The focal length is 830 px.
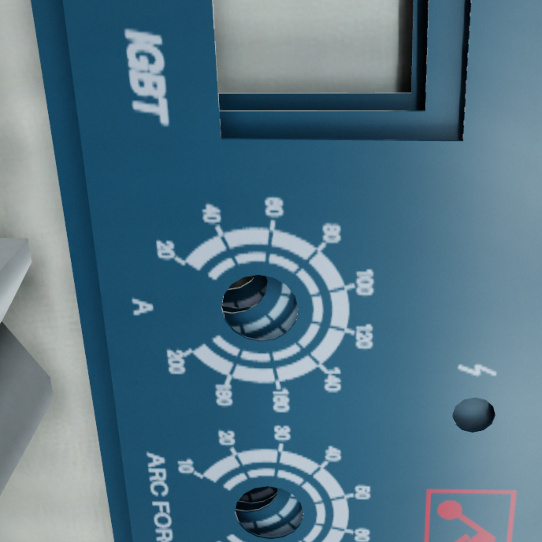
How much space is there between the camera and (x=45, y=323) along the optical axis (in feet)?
0.373

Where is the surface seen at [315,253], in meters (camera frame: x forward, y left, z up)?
(0.092, -0.005, 0.002)

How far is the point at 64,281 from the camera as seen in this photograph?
0.364 ft

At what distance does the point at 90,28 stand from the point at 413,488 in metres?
0.067

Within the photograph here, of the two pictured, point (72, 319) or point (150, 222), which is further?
point (72, 319)

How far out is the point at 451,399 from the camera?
100 millimetres

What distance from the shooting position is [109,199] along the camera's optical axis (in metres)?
0.092

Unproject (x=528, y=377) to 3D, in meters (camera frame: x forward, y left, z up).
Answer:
(0.097, -0.030, -0.013)

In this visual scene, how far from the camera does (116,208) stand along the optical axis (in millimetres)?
92

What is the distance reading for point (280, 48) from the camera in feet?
0.311

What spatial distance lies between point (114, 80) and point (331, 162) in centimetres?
2.4

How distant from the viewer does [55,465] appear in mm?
123

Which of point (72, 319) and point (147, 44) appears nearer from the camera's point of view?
point (147, 44)

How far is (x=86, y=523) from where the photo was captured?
0.414 ft

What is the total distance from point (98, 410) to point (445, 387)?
0.043m

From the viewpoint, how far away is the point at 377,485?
0.107 m

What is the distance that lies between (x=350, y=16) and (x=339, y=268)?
1.12 inches

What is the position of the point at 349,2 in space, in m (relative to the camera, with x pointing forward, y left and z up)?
(0.091, -0.009, 0.030)

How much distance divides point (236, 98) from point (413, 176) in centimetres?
2.1
